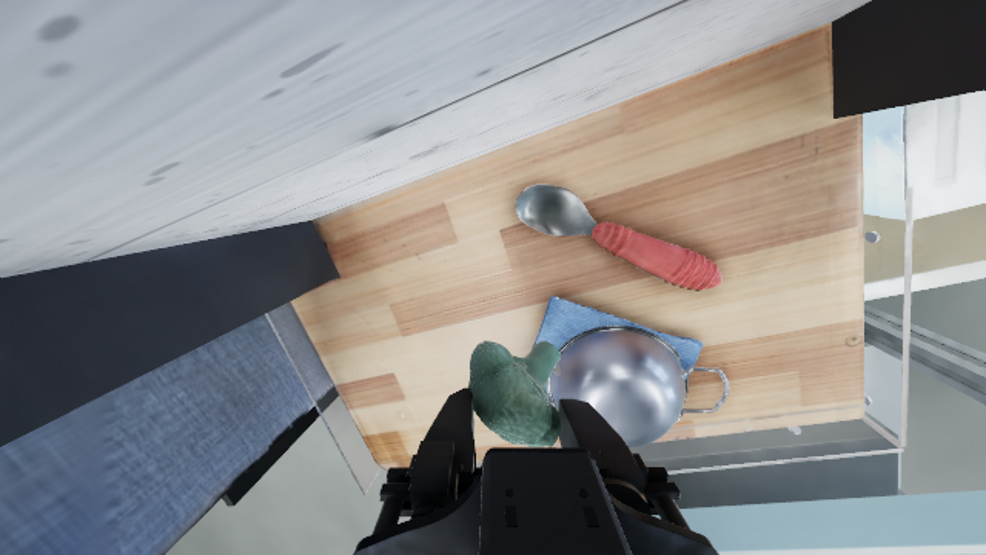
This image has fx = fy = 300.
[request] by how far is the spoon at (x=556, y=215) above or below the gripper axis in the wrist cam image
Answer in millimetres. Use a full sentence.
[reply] The up/down offset of the spoon from the tool axis, in the gripper frame, is 93 mm up.
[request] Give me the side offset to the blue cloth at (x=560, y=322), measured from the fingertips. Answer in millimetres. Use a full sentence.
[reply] The TCP must translate sideways to align with the blue cloth, by 36 mm right.
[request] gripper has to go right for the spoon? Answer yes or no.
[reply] yes
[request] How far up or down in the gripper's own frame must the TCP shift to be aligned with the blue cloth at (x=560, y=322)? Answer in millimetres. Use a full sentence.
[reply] In gripper coordinates, the vertical correction needed to align with the blue cloth at (x=560, y=322) is 18 mm up.
